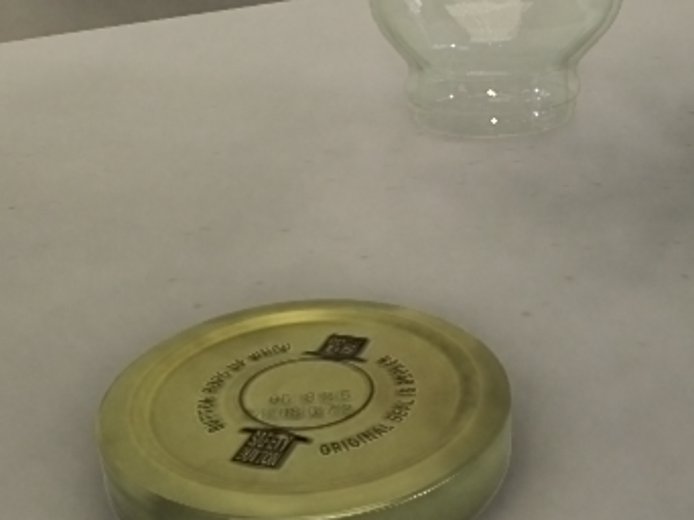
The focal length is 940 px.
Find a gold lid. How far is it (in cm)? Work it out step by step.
Pixel: (234, 474)
Endpoints: (95, 440), (511, 440)
Span in the image = 511 - 95 = 416 px
Physical span ≈ 6.1 cm
Distance = focal length * physical span / span in the image = 940 * 6.1 / 416 = 13.8 cm
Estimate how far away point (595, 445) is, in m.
0.15
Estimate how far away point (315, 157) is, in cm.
29.7
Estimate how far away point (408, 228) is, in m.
0.24
